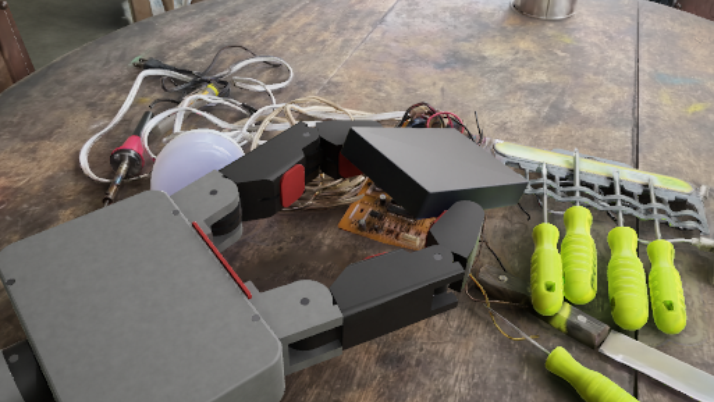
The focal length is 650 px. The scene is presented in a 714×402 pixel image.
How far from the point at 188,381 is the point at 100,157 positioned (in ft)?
1.373

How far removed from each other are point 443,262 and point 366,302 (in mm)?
62

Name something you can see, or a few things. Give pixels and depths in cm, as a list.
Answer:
- black electronic box (422, 156): 50.7 cm
- large screwdriver (575, 238): 53.1 cm
- knife (574, 319): 48.7 cm

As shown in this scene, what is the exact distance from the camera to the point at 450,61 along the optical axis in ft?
2.877

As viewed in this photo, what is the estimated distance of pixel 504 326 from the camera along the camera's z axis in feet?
1.647

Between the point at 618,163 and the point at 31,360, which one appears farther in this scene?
the point at 618,163

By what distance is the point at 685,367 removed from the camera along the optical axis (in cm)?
45.8

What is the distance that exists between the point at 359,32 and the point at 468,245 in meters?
0.593

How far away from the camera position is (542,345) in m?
0.486

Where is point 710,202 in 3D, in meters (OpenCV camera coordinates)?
(0.354, 0.002, 0.628)

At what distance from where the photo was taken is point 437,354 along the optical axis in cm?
48.3

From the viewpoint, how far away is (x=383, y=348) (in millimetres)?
489

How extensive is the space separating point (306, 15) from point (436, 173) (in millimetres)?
614

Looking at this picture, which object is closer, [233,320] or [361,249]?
[233,320]

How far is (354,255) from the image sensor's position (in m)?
0.571

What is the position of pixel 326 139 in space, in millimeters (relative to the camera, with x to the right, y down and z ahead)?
(-24, -50, 532)

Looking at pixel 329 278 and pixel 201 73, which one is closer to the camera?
pixel 329 278

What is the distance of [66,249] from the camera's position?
0.435 meters
